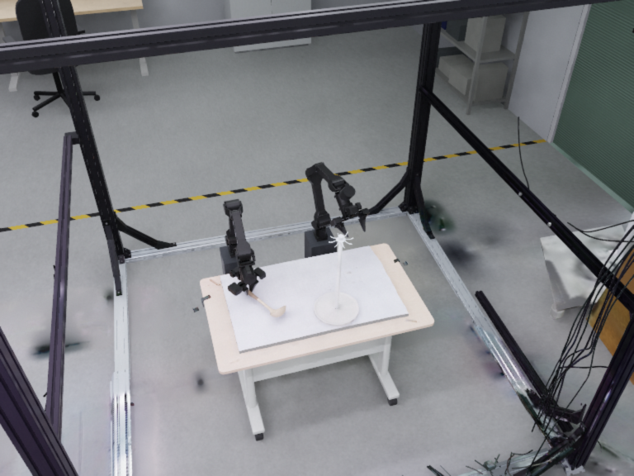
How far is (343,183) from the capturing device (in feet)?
9.129

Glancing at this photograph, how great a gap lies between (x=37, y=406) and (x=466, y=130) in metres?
2.560

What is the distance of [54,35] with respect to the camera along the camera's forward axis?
3010 millimetres

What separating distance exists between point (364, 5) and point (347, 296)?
1.798 m

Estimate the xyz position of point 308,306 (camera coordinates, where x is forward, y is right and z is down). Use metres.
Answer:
(2.793, -0.040, 0.318)

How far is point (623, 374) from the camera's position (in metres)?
2.379

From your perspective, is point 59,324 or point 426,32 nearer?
point 59,324

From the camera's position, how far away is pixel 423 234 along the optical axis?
165.09 inches

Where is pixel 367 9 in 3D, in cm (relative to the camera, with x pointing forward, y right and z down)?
(117.0, 9.9, -44.6)

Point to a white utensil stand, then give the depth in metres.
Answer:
(329, 313), 2.740 metres

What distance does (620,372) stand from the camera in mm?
2356

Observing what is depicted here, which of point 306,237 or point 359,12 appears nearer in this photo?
point 359,12

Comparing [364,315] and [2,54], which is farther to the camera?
[364,315]

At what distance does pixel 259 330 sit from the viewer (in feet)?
8.775

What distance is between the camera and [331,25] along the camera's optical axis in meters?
1.169

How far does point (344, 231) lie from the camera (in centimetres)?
274.3

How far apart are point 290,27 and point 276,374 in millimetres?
2071

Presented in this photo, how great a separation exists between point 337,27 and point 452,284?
112.09 inches
